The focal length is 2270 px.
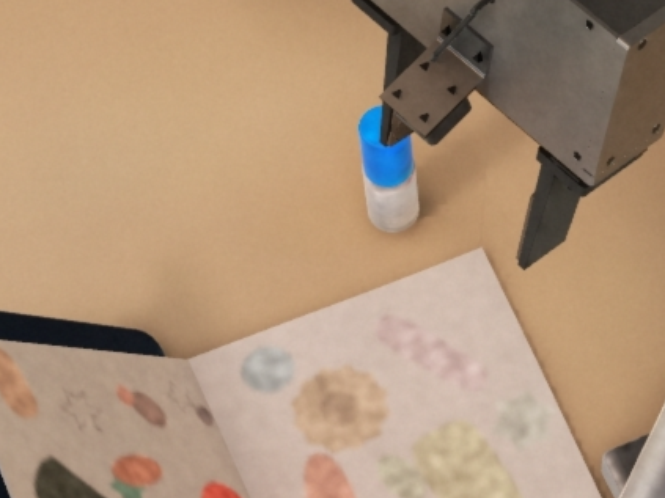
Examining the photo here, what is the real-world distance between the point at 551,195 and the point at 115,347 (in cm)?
24.3

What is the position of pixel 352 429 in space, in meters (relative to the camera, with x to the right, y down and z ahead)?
(0.010, 0.085, 1.072)

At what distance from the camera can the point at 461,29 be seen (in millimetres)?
889

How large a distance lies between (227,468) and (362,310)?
0.105m

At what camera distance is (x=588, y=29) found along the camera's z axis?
0.841 m

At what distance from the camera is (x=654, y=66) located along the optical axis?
0.858m

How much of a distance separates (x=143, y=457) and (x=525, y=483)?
178mm

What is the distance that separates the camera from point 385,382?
1082 millimetres

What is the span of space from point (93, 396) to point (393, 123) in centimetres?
18.3

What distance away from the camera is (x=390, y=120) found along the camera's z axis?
100.3cm

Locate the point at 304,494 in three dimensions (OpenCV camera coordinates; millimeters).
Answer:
(-13, 114, 1057)

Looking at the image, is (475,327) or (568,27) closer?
(568,27)

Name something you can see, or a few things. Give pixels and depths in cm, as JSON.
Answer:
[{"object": "glue stick", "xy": [395, 217], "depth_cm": 111.1}]

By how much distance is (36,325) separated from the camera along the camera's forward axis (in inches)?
40.83

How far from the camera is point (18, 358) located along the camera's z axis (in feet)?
3.292

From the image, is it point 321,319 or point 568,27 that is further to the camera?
point 321,319

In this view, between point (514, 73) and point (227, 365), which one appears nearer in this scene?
point (514, 73)

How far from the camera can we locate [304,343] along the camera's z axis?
1.095 meters
